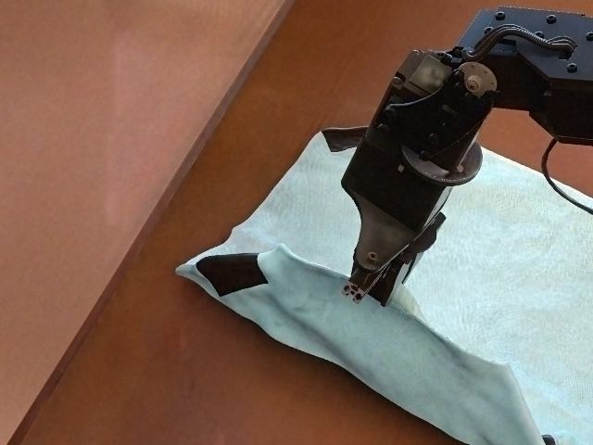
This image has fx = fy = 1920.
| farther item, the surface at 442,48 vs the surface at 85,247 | The surface at 442,48 |
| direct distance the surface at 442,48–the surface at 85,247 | 0.352 m |
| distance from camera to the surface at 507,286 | 1.122 m |
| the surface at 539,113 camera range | 0.833 m |
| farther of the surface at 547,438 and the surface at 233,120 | The surface at 233,120 |
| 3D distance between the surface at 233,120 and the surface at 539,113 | 0.391 m |
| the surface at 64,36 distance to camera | 1.064 m |
